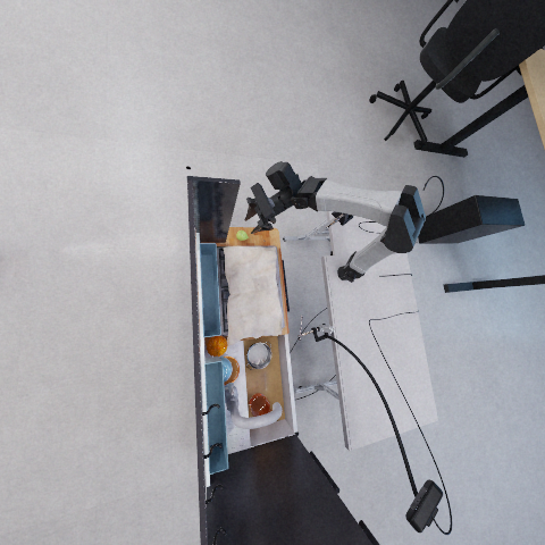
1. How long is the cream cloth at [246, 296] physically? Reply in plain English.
12in end to end.
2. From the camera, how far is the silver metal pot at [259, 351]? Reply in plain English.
Around 32in.
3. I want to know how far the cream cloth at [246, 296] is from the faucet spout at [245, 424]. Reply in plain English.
Approximately 14in.
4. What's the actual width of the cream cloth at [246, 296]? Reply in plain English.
The cream cloth at [246, 296]: about 6in.
